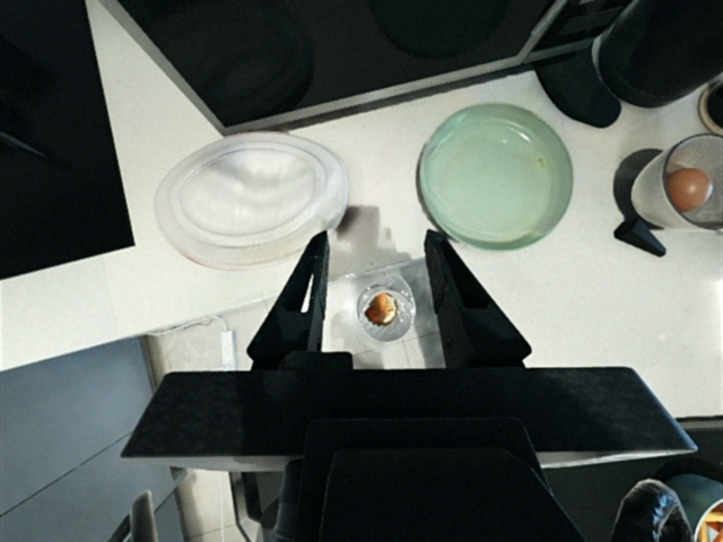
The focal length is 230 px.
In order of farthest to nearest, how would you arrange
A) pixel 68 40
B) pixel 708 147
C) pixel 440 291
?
1. pixel 68 40
2. pixel 708 147
3. pixel 440 291

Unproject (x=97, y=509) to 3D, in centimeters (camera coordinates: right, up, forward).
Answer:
(-84.0, -76.1, 74.3)

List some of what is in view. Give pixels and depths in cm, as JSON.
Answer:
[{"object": "round container", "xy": [384, 334], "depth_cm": 92.6}, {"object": "oval kitchenware", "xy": [284, 188], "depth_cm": 28.1}, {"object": "power strip", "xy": [227, 360], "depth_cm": 110.7}, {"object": "green plate", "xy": [521, 190], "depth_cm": 33.1}]

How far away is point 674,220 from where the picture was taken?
278mm

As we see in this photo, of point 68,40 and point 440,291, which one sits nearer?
point 440,291

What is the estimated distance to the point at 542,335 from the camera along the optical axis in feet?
1.055

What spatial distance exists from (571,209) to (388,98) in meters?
0.309

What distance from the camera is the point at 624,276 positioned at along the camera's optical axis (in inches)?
12.91

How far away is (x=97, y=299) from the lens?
321 mm

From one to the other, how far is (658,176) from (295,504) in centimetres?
46.0

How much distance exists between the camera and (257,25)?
0.194m

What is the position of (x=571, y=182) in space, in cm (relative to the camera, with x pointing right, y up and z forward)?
(27.4, 11.6, 30.5)

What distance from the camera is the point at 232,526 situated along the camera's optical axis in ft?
3.560

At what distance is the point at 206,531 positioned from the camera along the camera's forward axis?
108.3cm

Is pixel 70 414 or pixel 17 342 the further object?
pixel 70 414

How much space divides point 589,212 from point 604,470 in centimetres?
34.6

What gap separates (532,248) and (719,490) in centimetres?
33.5

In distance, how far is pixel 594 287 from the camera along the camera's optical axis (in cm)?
32.7
